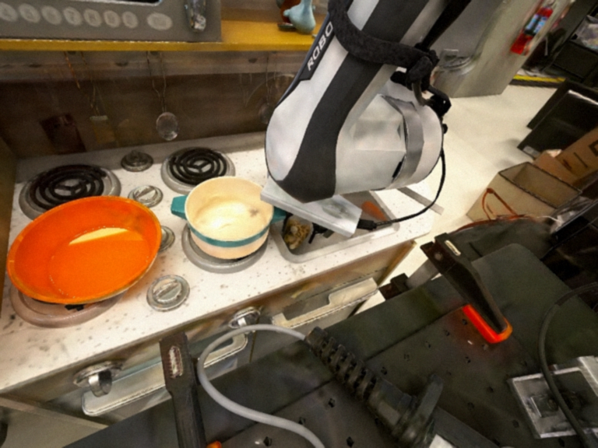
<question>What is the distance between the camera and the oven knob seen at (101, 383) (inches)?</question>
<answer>13.5 inches.</answer>
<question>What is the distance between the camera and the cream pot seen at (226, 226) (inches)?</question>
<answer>17.7 inches.</answer>
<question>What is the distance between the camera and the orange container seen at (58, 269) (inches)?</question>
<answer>14.2 inches.</answer>
